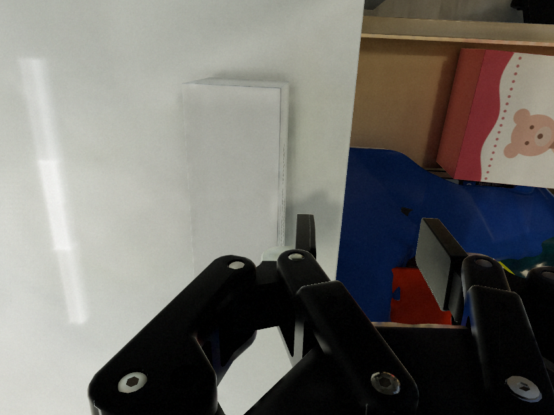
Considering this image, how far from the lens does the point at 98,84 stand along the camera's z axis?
279mm

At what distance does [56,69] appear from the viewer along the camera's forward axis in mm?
278

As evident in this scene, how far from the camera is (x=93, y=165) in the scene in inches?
11.89

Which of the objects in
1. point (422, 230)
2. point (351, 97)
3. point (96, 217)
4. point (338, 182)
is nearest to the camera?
point (422, 230)

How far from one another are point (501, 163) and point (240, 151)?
11.92 inches

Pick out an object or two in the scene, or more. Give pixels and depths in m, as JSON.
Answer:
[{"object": "teddy bear box", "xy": [540, 108], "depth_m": 0.368}]

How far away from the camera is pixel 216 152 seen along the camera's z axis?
229 mm

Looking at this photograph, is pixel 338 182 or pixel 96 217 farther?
pixel 96 217

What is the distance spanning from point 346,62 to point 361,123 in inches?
8.26

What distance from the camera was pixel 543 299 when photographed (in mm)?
113

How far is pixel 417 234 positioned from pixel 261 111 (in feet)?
0.962

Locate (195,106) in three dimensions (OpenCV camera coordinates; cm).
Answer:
(-4.5, -5.7, 22.0)

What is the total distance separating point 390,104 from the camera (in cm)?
44.5

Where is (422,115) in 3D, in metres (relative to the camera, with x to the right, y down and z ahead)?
(0.171, -0.107, 0.446)

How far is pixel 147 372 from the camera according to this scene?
8.0 cm

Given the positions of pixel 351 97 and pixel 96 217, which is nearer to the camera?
pixel 351 97

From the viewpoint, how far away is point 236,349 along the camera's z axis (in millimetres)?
119
